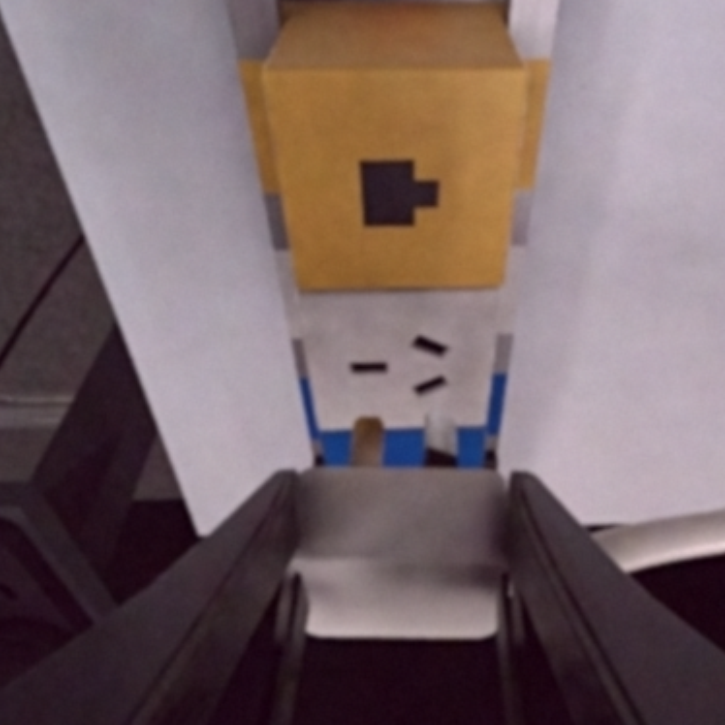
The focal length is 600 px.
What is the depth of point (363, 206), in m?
0.113
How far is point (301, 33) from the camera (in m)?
0.110
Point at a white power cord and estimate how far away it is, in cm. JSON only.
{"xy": [632, 539], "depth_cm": 10.4}
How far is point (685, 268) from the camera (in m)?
0.193
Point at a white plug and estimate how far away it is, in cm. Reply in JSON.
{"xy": [375, 547], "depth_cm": 8.8}
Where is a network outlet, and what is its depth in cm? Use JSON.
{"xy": [398, 92], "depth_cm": 9.9}
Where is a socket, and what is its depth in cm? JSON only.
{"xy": [361, 336], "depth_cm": 13.4}
